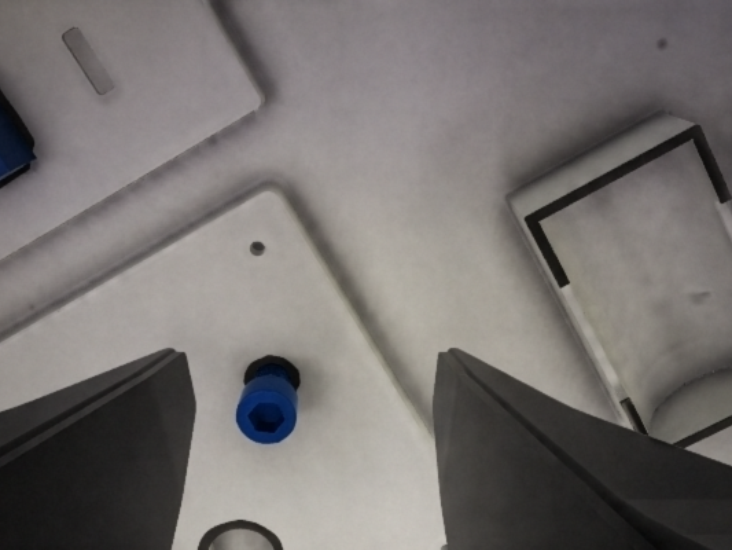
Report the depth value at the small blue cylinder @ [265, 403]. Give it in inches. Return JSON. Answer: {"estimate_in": 7.3}
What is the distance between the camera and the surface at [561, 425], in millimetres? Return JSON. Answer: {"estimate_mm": 62}
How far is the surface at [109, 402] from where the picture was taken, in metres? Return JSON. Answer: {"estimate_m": 0.073}
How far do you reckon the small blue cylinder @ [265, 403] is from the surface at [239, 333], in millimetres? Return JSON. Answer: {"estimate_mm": 19}
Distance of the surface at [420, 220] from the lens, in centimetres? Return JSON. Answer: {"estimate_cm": 19.7}
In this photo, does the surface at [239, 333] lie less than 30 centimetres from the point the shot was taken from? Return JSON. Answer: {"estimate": true}
